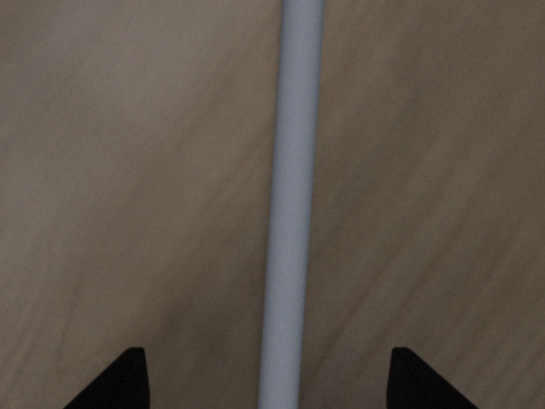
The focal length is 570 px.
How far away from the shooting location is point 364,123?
0.172 meters

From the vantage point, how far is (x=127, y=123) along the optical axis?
6.41 inches

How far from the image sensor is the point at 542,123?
180 millimetres

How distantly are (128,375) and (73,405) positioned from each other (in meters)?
0.012

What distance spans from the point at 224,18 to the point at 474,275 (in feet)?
0.360

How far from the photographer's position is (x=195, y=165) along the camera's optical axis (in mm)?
167

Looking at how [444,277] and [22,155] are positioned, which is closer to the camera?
[22,155]

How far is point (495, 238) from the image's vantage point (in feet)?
0.600

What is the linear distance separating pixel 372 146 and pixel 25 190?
102mm

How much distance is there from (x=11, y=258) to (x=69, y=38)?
65 millimetres

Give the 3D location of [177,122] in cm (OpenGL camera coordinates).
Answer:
(-2.7, 2.4, -16.5)

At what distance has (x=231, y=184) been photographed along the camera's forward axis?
0.555 ft

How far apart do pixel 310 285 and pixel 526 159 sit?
7.8 centimetres

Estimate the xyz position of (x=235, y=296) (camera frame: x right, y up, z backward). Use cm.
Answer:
(-1.1, -2.8, -17.3)

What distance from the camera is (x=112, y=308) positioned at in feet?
0.553

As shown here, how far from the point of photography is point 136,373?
0.100 metres

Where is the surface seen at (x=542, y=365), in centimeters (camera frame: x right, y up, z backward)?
(8.8, -5.2, -19.1)

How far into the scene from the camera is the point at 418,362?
0.100 metres

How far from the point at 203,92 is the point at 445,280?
9.5 cm
